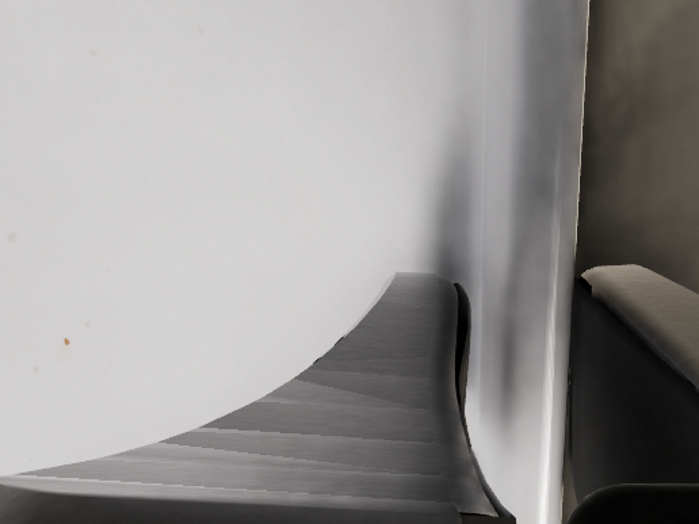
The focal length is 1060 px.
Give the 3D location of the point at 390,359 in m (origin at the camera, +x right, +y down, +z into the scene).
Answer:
(0.003, 0.007, 0.077)

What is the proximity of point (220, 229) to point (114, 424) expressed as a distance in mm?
39

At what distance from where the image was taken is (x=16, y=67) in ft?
0.45

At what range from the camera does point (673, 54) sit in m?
0.10

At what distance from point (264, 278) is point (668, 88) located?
52 millimetres

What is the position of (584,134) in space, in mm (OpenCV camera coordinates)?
(24, -13, 107)

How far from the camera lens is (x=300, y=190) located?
0.398 feet

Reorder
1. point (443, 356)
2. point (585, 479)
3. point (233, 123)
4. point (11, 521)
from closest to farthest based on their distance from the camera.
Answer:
1. point (11, 521)
2. point (443, 356)
3. point (585, 479)
4. point (233, 123)

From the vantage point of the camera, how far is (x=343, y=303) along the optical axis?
124 millimetres

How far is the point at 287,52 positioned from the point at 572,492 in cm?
5.9

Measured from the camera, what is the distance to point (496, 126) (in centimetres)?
9.9

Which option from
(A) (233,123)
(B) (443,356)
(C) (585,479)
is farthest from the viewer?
(A) (233,123)

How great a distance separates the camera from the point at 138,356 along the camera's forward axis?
0.14 metres

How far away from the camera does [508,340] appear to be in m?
0.10

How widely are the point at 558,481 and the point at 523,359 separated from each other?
1.4cm

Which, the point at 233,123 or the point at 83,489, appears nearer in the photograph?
the point at 83,489

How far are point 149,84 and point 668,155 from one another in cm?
6.1

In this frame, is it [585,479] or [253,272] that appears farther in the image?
[253,272]

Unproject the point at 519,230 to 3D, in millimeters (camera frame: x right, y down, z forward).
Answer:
(16, -3, 98)

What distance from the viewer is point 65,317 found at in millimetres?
149

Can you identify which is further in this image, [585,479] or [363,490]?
[585,479]

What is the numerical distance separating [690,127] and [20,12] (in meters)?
0.08

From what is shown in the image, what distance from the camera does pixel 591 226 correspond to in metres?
0.11
